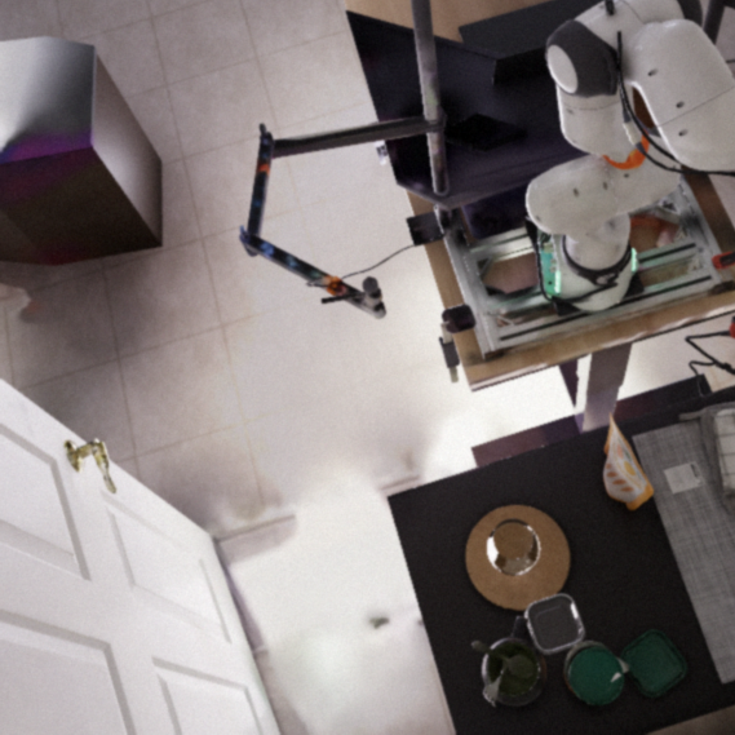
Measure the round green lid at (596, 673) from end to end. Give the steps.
True size ≈ 8.8 cm
Edge pixels: (596, 647), (596, 705)
Size in pixels = 705 - 647 = 58 px
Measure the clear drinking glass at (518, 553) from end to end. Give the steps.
True size ≈ 9.7 cm
Edge pixels: (494, 529), (533, 568)
Size in pixels = √((533 - 494)² + (568 - 529)²) = 55 px
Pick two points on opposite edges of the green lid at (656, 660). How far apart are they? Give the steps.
True size ≈ 9.2 cm
Edge pixels: (631, 679), (675, 647)
Size in pixels = √((675 - 631)² + (679 - 647)²) = 54 px
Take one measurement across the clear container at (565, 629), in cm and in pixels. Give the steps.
True size ≈ 8.7 cm
Edge pixels: (546, 598), (563, 649)
Size in pixels = √((563 - 546)² + (649 - 598)²) = 54 px
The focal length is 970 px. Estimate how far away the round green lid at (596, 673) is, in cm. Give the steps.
Distance = focal length × true size / size in pixels = 970 × 8.8 / 58 = 147.2 cm
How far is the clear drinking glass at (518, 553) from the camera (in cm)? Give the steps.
Distance = focal length × true size / size in pixels = 970 × 9.7 / 55 = 171.1 cm
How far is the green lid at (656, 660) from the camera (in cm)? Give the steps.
Distance = focal length × true size / size in pixels = 970 × 9.2 / 54 = 165.3 cm
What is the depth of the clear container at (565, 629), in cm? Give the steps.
Distance = focal length × true size / size in pixels = 970 × 8.7 / 54 = 156.3 cm
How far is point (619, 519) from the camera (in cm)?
172.7
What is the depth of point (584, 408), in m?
2.269
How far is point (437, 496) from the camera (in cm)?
178.0
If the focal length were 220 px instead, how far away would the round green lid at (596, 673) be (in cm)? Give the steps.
Distance = focal length × true size / size in pixels = 220 × 8.8 / 58 = 33.4 cm
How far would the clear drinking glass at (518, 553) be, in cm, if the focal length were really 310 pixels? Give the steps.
Distance = focal length × true size / size in pixels = 310 × 9.7 / 55 = 54.7 cm
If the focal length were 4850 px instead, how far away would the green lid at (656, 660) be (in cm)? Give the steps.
Distance = focal length × true size / size in pixels = 4850 × 9.2 / 54 = 826.3 cm
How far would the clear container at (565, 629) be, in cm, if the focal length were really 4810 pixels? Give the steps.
Distance = focal length × true size / size in pixels = 4810 × 8.7 / 54 = 774.9 cm
